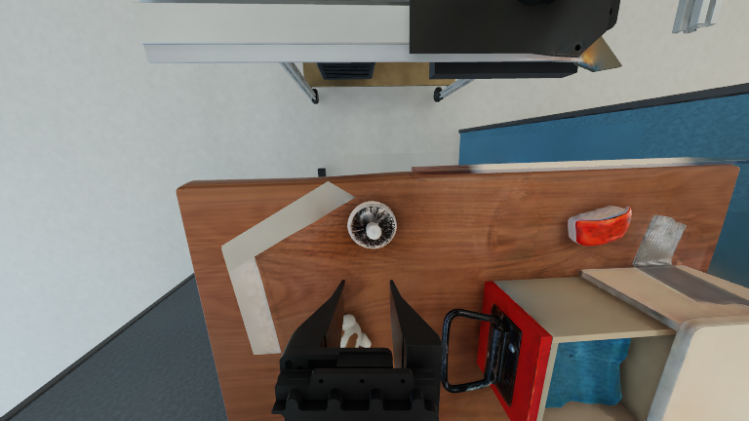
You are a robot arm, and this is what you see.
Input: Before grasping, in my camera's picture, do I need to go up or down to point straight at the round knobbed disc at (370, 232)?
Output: up
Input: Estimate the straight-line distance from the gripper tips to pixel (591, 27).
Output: about 0.282 m
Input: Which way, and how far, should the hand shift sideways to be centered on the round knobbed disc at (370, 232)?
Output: right: 0.002 m
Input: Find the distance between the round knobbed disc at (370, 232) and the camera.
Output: about 0.215 m
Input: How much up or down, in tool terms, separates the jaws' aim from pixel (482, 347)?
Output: down: 0.111 m
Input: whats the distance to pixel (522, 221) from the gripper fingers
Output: about 0.184 m
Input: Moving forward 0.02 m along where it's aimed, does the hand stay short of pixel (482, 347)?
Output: yep
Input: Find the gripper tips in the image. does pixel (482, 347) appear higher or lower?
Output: lower
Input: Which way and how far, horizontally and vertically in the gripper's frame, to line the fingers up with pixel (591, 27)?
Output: right: 0.182 m; up: 0.214 m
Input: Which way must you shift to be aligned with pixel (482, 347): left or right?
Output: right
